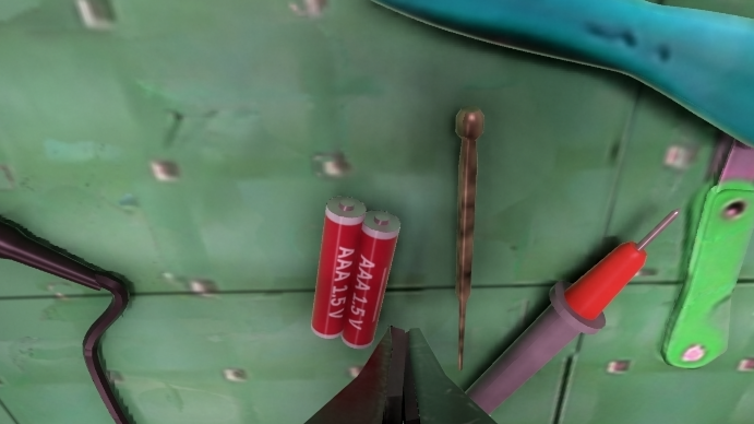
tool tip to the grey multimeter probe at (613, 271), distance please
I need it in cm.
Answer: 5.6 centimeters, roughly.
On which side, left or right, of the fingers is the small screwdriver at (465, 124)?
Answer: It's right for the small screwdriver at (465, 124).
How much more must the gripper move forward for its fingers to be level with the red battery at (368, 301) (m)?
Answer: 0.005 meters ahead.
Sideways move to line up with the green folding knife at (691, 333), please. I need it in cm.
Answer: 8.6 centimeters right or so.
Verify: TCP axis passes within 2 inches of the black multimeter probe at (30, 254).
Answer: No
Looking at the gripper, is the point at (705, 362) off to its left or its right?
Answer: Right, I think.
